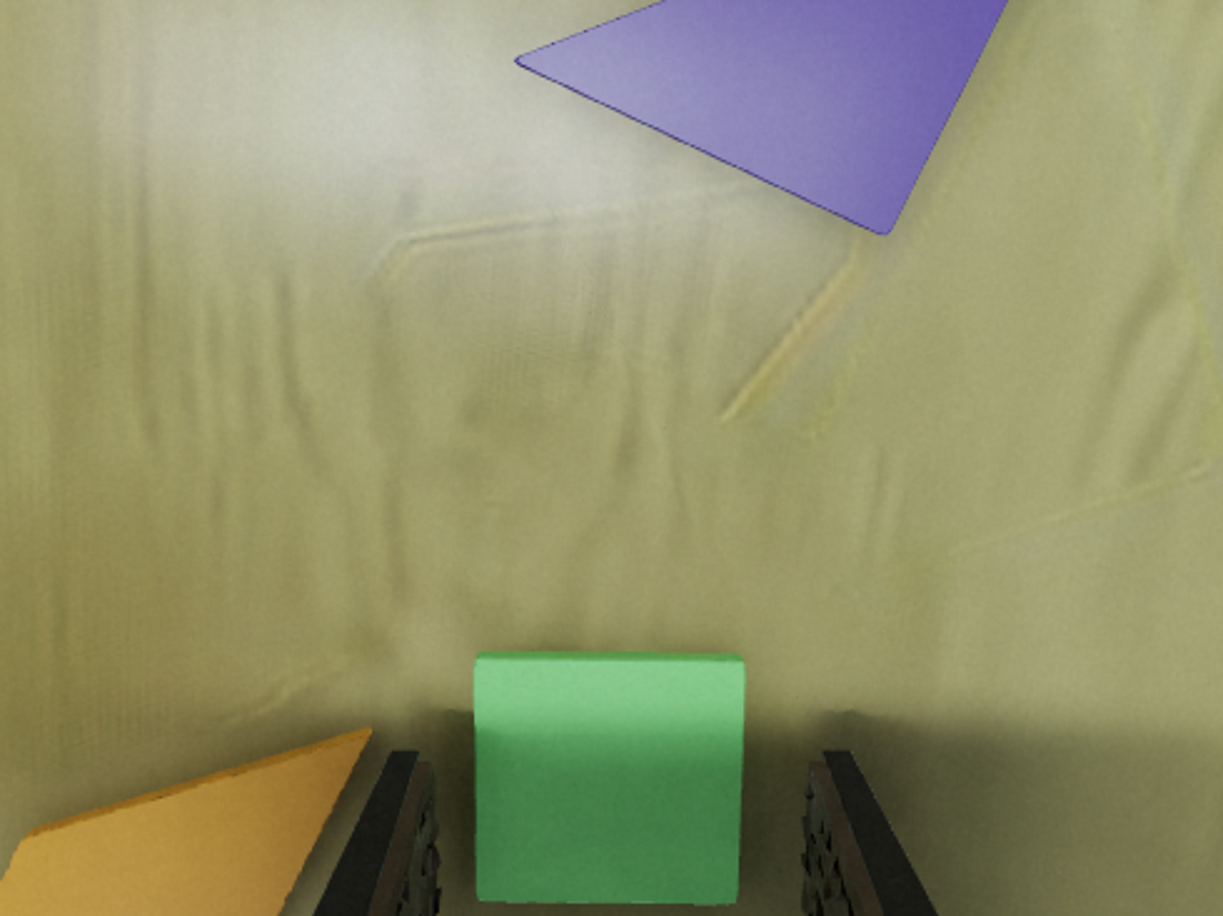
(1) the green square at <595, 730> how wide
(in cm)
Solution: 4.2
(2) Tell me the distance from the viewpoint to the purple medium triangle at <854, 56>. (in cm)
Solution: 14.1
